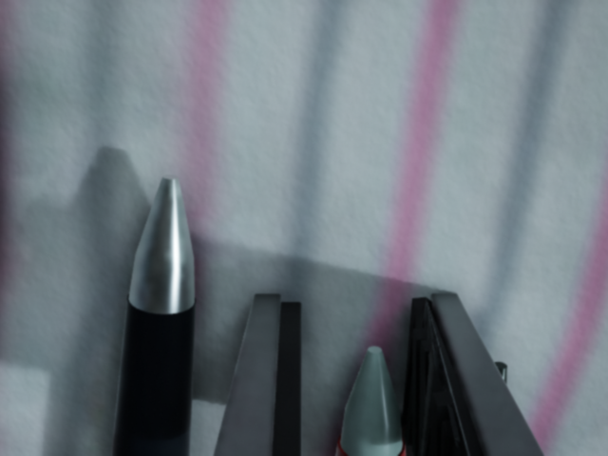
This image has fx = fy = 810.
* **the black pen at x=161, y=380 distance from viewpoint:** 11.1 centimeters
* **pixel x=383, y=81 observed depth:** 10.8 centimeters
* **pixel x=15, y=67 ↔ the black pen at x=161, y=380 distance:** 4.6 centimeters
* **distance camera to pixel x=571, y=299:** 12.1 centimeters
